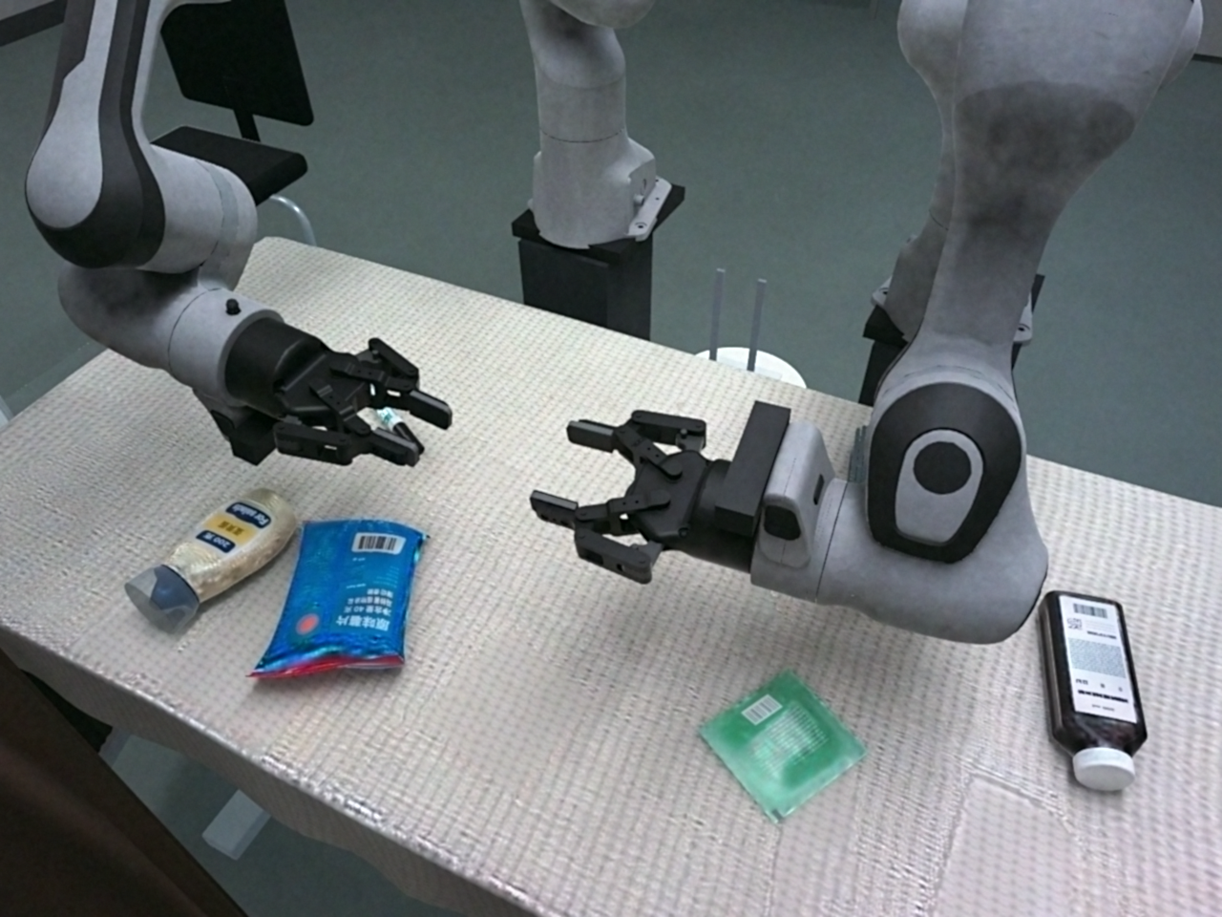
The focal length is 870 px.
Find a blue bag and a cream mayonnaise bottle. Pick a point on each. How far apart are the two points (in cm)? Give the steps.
Blue bag: pixel (356, 625), depth: about 71.8 cm
Cream mayonnaise bottle: pixel (217, 562), depth: about 75.8 cm
Difference in the image plane: about 14.1 cm
Depth difference = 75.8 - 71.8 = 4.0 cm
Distance = sqrt(difference in the image plane^2 + depth difference^2) = sqrt(14.1^2 + 4.0^2) = 14.7 cm
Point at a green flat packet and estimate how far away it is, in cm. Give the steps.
Position in the image: (797, 746)
Edges: (746, 697), (821, 788)
Size in pixels = sqrt((821 - 746)^2 + (788 - 697)^2) = 118 px
Physical size: about 8.8 cm
Depth = focal length * physical size / size in pixels = 870 * 8.8 / 118 = 64.9 cm
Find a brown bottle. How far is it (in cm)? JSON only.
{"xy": [1098, 712], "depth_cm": 65.5}
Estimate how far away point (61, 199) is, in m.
0.606
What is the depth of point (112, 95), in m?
0.612
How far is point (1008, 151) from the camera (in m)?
0.489
